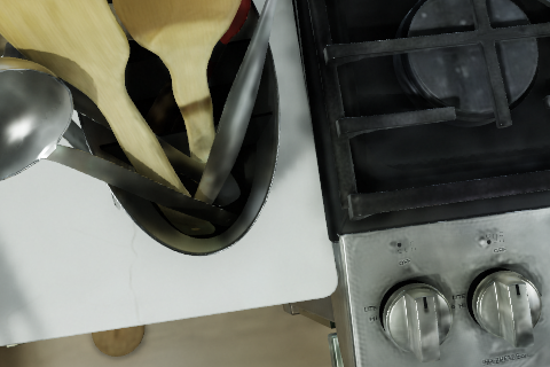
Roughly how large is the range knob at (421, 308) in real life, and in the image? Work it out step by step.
Physical size ≈ 5.2 cm
Endpoints: (405, 351), (430, 285)
Size in the image = √((430 - 405)² + (351 - 285)²) = 71 px
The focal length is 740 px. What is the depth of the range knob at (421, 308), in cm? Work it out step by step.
Depth = focal length · physical size / size in the image = 740 · 5.2 / 71 = 54.2 cm
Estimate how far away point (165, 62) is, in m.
0.39
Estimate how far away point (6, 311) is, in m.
0.55
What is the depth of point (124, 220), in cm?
56.9
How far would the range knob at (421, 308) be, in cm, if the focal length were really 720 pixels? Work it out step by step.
Depth = focal length · physical size / size in the image = 720 · 5.2 / 71 = 52.7 cm
